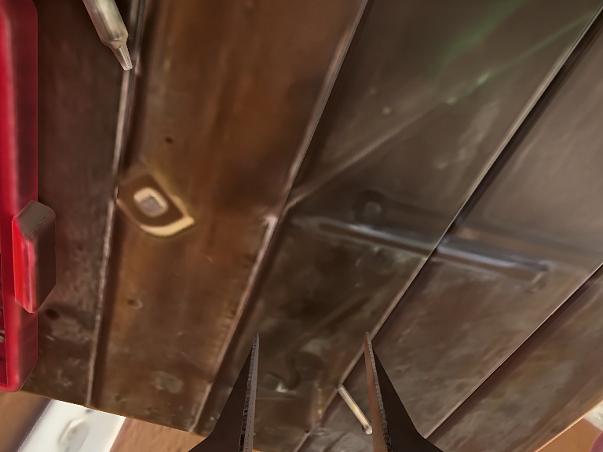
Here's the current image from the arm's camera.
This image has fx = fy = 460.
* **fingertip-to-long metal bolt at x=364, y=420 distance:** 22.3 cm
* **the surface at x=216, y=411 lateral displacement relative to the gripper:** 6.2 cm to the left
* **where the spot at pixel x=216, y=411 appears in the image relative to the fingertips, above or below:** below
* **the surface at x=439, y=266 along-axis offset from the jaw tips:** 9.7 cm
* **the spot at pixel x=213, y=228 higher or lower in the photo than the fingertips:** higher
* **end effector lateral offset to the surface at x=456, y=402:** 9.9 cm to the right
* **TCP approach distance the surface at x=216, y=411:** 9.9 cm
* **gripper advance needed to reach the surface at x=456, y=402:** 9.1 cm
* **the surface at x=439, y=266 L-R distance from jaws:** 6.8 cm to the right
